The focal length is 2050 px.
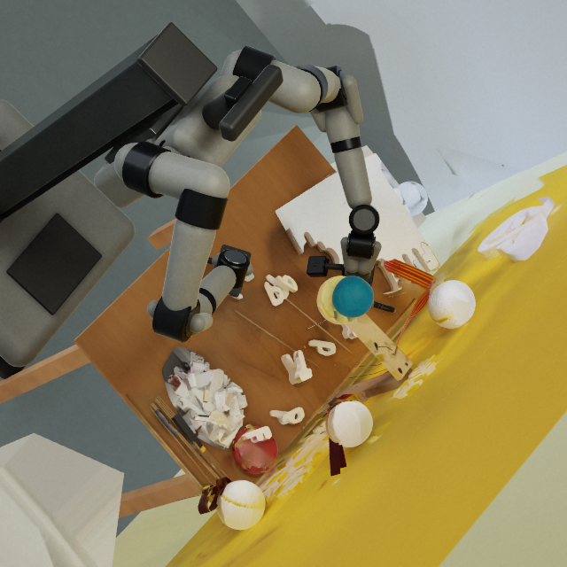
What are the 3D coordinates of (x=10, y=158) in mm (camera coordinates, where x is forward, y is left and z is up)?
(4385, 586, 269)

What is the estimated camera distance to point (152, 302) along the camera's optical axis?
3.88 metres

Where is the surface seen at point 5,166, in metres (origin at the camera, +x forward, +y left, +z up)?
(4.424, 0.601, 0.254)

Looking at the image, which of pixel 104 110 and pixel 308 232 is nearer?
pixel 104 110

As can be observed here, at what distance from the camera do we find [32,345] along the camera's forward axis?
4695 mm

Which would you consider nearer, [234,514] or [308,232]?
[234,514]

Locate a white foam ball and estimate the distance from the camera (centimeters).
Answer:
(244,510), 411.1 centimeters

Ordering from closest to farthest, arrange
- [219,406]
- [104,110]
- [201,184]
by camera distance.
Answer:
[201,184]
[104,110]
[219,406]

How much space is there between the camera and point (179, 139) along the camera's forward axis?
3.86m

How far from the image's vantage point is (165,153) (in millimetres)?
3843

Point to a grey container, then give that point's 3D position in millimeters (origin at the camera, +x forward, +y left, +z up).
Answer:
[181, 358], at (4316, 216, -158)

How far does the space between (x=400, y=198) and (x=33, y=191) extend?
2.756 feet

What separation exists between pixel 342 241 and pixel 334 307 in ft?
0.76

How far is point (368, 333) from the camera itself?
420.1cm

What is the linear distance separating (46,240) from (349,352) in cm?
77.8

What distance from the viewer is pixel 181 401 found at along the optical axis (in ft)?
14.04

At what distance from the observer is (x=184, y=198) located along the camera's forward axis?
3.78 metres

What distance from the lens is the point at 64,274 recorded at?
4762 millimetres

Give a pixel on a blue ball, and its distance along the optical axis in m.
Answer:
[352,300], 4.096 m

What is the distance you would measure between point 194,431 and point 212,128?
729 mm
